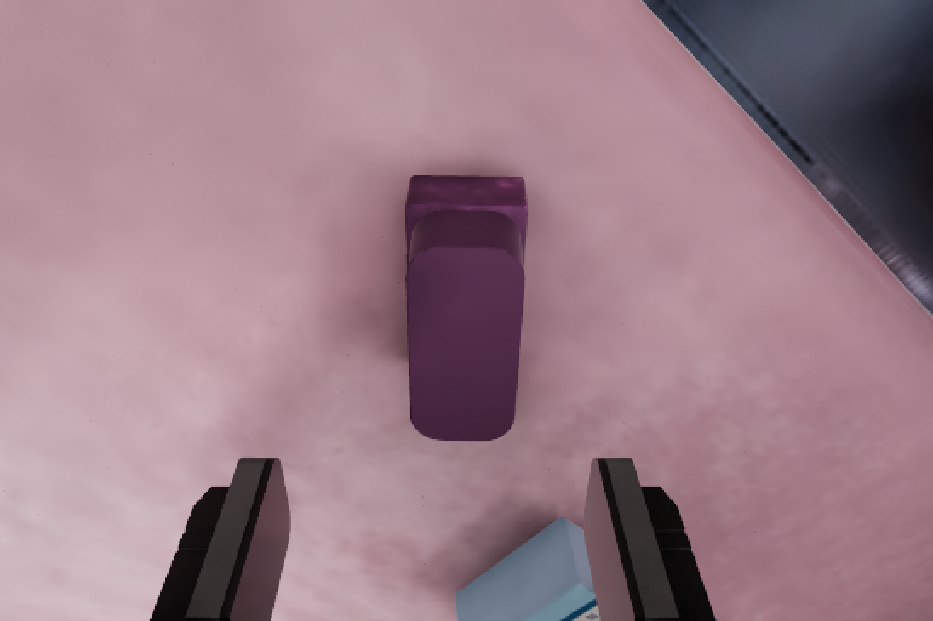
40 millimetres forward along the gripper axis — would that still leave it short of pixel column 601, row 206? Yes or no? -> yes
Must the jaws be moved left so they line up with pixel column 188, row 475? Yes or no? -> yes
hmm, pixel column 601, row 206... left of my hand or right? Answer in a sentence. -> To bring the tool in line with pixel column 601, row 206, nudge it right.
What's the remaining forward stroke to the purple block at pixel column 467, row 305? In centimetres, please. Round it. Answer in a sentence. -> The purple block at pixel column 467, row 305 lies ahead of the gripper tips, along the gripper axis, by 5 centimetres.
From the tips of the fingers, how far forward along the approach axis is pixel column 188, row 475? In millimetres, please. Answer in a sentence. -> For the fingertips to be even with pixel column 188, row 475, the arm must advance 94 millimetres.
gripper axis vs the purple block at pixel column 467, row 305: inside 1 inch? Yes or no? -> yes
